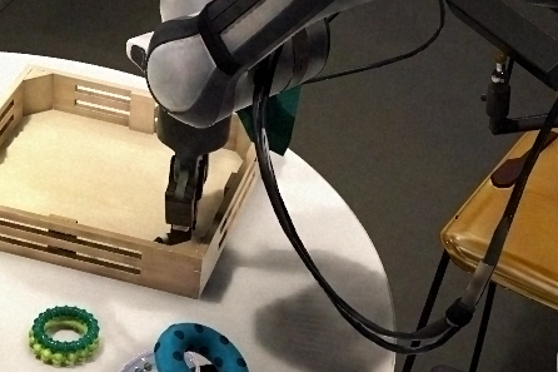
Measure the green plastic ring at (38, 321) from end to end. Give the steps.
Physical size ≈ 6.5 cm
Endpoints: (31, 329), (100, 329)
Size in the image = 100 - 31 = 69 px
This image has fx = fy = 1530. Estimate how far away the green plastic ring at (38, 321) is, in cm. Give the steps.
Distance = focal length × physical size / size in the image = 1530 × 6.5 / 69 = 144.1 cm
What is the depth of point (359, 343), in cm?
151.2
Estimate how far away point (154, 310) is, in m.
1.528
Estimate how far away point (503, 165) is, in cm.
235.8
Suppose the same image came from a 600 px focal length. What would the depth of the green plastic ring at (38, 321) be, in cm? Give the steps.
Distance = focal length × physical size / size in the image = 600 × 6.5 / 69 = 56.5 cm
